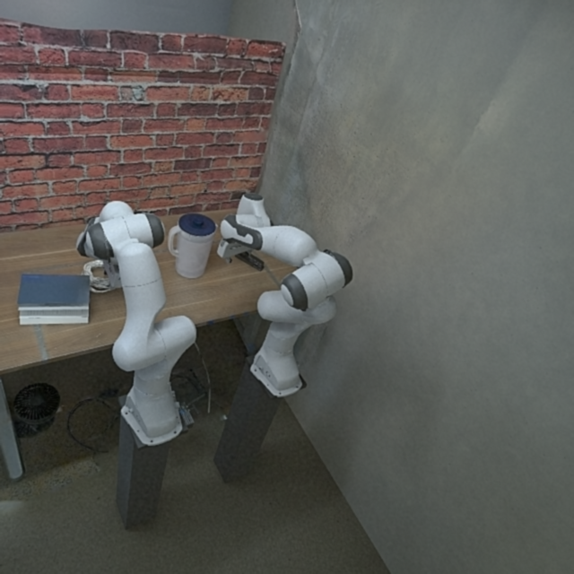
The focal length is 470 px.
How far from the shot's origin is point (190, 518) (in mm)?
2220

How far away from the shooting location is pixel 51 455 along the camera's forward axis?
7.429 ft

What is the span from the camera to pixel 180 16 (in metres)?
2.504

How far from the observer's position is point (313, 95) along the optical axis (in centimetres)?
215.8

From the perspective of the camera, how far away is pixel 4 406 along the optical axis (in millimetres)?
2233

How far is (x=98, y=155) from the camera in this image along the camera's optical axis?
202.7cm

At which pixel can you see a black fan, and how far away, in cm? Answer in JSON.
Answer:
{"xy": [39, 401], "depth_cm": 235.1}

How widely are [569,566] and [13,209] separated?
245.9 centimetres

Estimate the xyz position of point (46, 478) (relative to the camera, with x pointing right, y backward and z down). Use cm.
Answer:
(-111.8, -218.3, 88.9)

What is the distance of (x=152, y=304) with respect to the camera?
131.8 centimetres

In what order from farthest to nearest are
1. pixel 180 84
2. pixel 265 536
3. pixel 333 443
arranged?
pixel 333 443, pixel 265 536, pixel 180 84

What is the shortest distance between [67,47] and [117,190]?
2.134 ft

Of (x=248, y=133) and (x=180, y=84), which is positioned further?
(x=248, y=133)

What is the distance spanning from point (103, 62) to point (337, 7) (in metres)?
0.962

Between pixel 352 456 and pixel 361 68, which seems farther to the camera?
pixel 352 456

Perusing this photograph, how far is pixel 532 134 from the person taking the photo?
1.371 meters

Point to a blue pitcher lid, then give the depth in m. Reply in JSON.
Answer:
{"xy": [201, 224], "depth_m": 1.995}

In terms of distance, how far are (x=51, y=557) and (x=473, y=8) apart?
101.68 inches

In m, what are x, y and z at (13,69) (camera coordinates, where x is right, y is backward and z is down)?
(-0.963, -1.657, -0.767)
